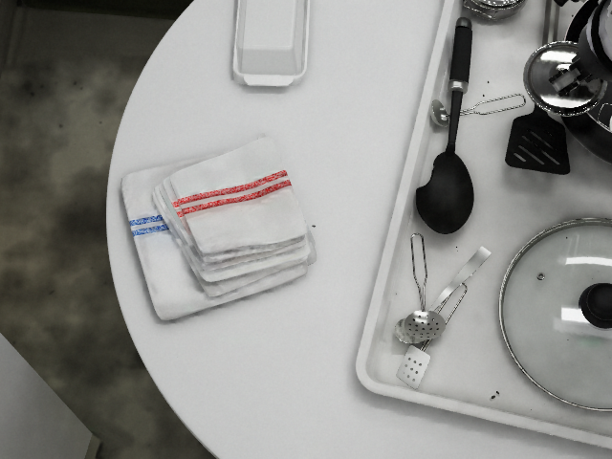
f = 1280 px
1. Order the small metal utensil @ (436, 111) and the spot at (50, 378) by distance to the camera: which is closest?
small metal utensil @ (436, 111)
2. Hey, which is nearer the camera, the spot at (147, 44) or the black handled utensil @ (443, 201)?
black handled utensil @ (443, 201)
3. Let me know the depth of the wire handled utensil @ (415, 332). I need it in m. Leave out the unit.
1.56
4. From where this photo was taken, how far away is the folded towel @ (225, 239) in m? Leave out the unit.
1.56
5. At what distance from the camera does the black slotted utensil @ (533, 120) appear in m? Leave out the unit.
1.67
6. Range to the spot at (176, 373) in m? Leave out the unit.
1.57
